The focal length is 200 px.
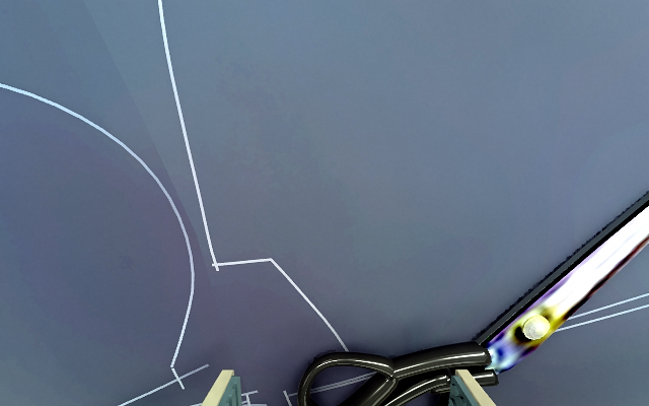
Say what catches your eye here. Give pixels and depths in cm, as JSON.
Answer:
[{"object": "black handled scissors", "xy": [561, 286], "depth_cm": 12.7}]

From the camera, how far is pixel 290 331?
0.137m

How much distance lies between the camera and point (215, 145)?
11.5cm

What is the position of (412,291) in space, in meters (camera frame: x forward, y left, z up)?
(0.134, -0.058, -0.059)

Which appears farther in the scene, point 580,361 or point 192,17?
point 580,361

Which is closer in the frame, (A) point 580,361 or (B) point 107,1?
(B) point 107,1

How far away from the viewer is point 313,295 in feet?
0.435

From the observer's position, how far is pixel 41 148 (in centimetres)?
11.2

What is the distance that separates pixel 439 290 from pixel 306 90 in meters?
0.150

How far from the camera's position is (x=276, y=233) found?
4.91 inches

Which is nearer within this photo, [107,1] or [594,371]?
[107,1]

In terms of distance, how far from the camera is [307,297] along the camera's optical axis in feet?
0.436

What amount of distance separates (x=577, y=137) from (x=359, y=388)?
0.213 m

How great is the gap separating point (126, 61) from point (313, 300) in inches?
6.79

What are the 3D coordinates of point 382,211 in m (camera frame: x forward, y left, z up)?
(0.124, -0.036, -0.005)

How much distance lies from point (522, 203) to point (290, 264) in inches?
5.93

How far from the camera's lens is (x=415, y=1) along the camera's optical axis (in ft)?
0.344

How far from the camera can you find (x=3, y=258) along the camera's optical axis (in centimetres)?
12.3
